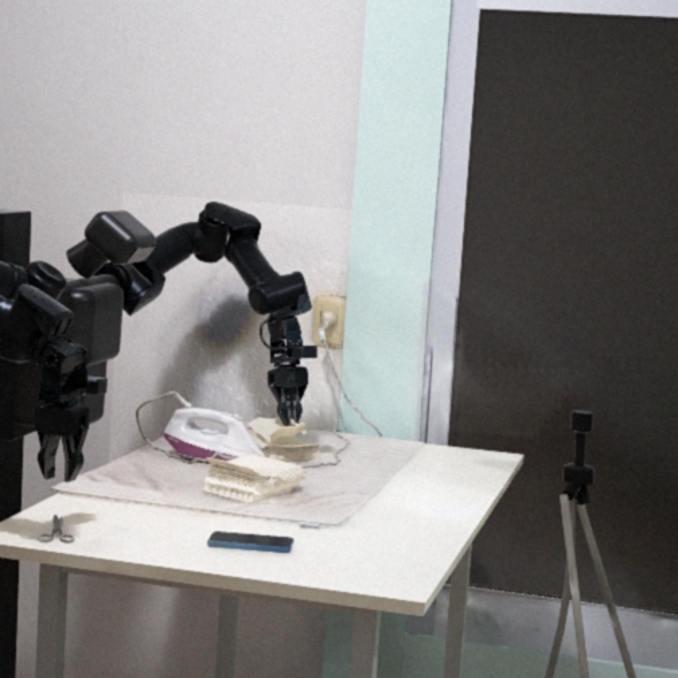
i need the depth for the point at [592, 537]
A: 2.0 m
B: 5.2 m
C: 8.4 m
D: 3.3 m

D: 3.3 m

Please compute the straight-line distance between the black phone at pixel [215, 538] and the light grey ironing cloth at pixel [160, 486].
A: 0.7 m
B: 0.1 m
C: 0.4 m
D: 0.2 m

C: 0.4 m

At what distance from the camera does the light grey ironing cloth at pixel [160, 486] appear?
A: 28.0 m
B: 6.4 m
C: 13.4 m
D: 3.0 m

D: 3.0 m

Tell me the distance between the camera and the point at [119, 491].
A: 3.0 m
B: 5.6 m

A: 3.0 m

